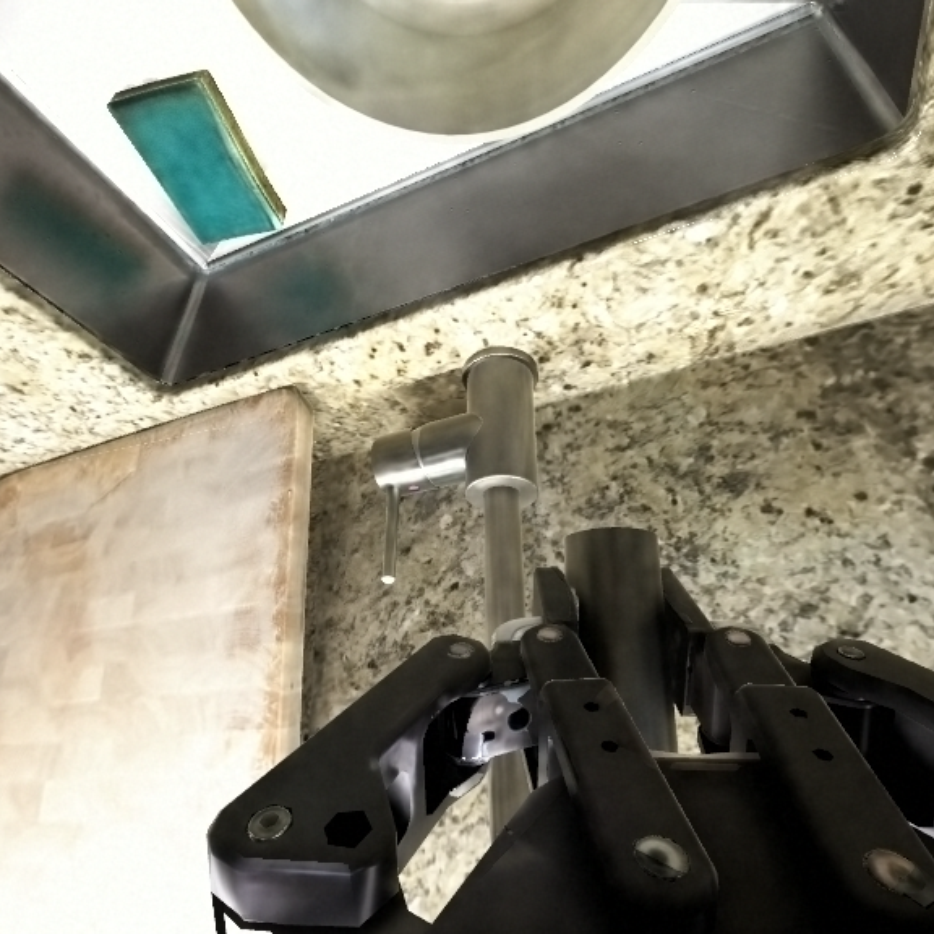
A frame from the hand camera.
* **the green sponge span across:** 80 millimetres.
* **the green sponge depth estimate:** 426 millimetres.
